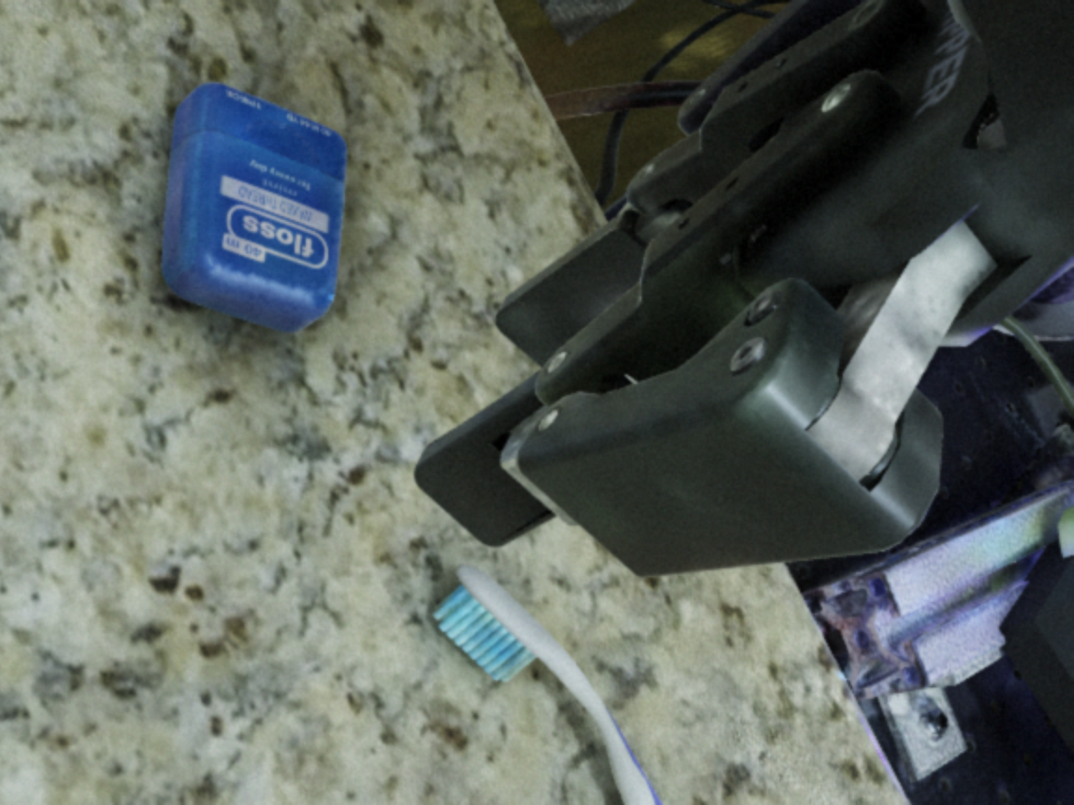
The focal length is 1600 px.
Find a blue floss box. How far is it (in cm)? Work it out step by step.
Pixel: (230, 233)
Opposite edges: (243, 320), (265, 101)
Span in pixels = sqrt((265 - 243)**2 + (320 - 101)**2) = 220 px
Physical span ~ 5.2 cm
Distance from the camera = focal length * physical span / span in pixels = 1600 * 5.2 / 220 = 37.8 cm
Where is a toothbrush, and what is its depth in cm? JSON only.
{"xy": [513, 632], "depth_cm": 36.5}
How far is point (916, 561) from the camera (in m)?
0.579
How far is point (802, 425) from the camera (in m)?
0.183
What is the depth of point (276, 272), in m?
0.358
